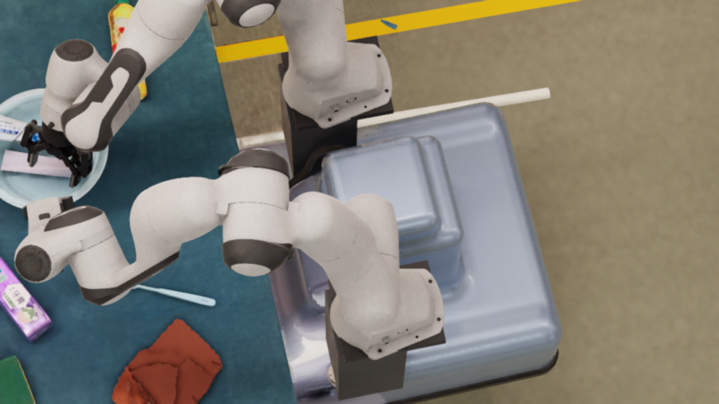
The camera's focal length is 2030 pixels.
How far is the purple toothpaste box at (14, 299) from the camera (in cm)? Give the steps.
Physical size ~ 5.9 cm
Edges: (3, 309), (27, 290)
Size in the image = sqrt((27 - 3)**2 + (309 - 290)**2) = 31 px
Depth = focal length * physical size / size in the image = 2030 * 5.9 / 31 = 386.4 cm
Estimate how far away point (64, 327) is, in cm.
401.6
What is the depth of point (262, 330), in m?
4.02
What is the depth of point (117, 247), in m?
3.68
